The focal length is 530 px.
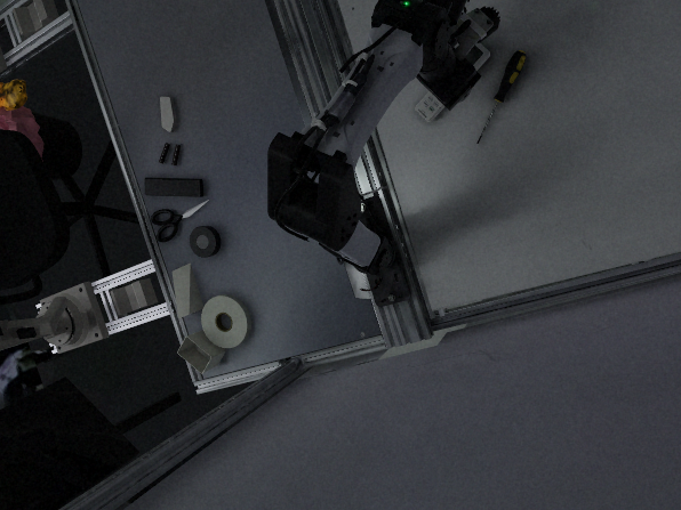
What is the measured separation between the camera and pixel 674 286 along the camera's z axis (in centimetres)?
78.6

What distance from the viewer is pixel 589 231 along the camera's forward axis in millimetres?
855

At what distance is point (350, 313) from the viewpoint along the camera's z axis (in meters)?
1.025

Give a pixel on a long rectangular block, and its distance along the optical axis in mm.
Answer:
[192, 184], 1108 mm

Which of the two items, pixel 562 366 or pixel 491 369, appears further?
pixel 491 369

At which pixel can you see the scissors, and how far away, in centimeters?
(167,225), 115.2 centimeters

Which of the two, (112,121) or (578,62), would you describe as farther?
(112,121)

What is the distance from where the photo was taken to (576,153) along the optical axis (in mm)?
848

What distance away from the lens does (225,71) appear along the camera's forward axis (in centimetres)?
106.2

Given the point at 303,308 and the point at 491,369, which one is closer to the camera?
the point at 491,369

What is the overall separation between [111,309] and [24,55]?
0.625 metres

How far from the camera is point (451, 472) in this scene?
17.55 inches

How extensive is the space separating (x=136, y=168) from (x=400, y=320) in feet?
2.184

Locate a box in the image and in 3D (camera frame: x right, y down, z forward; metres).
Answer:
[201,353], at (-0.304, 0.216, 1.169)

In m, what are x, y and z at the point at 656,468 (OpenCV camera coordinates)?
(0.215, 0.145, 0.348)

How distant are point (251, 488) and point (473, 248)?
1.827 feet

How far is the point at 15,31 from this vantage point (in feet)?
4.149

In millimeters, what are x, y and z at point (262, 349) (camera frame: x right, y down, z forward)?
(-163, 199, 1112)

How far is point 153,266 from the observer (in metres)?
1.209

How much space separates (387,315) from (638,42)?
1.993 ft
